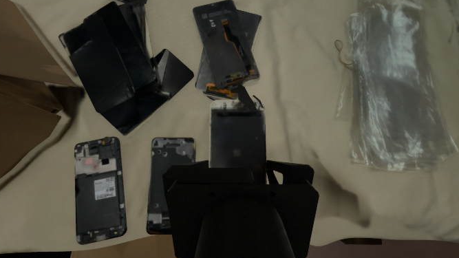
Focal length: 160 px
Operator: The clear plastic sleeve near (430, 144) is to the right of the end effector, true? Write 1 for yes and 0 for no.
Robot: 1
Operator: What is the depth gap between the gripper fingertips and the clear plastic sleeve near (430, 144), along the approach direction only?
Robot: Around 3.5 centimetres to go.
